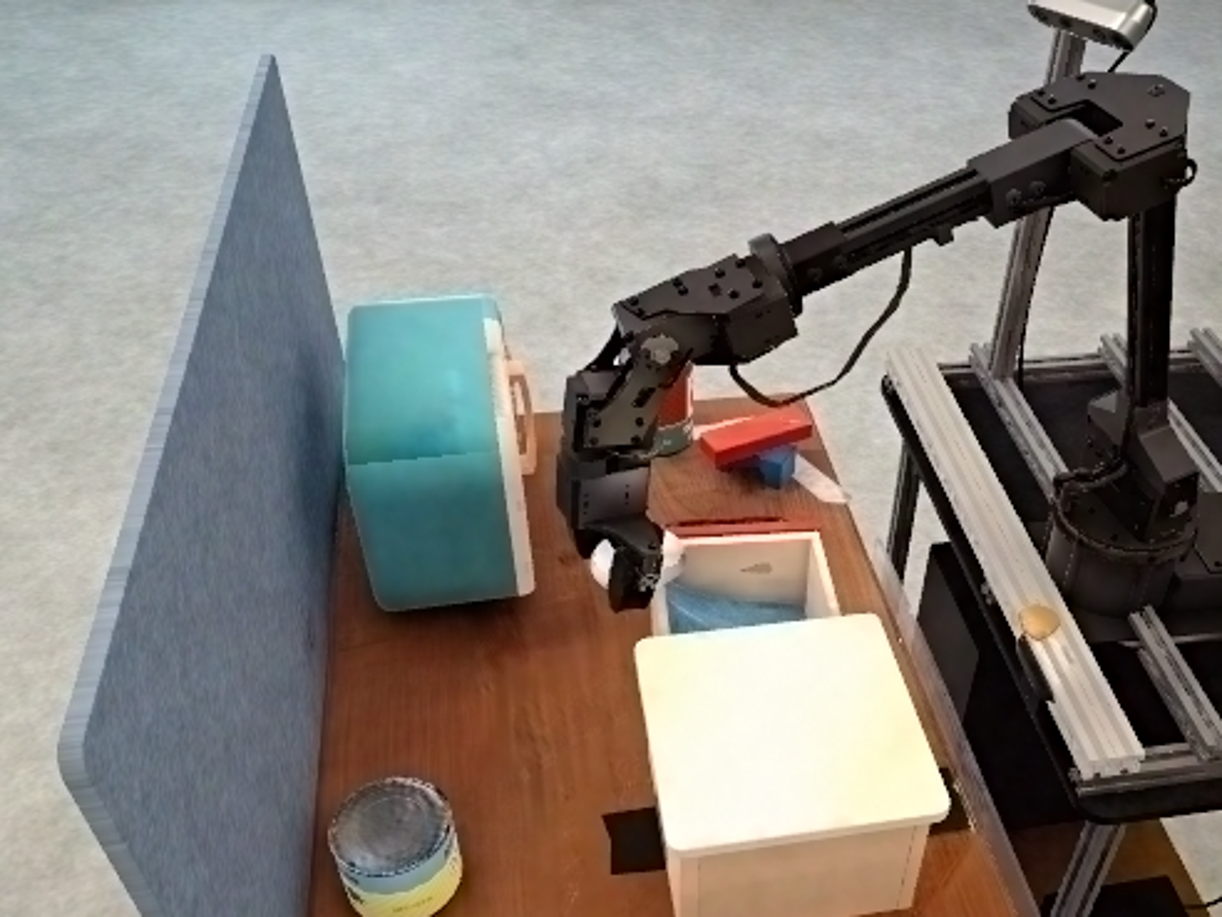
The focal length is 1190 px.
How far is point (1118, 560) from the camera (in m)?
0.82
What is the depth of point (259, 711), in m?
0.61
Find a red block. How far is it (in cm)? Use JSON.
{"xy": [761, 433], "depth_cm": 93.8}
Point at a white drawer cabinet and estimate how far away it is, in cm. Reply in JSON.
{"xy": [763, 806], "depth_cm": 60.3}
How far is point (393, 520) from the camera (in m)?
0.75
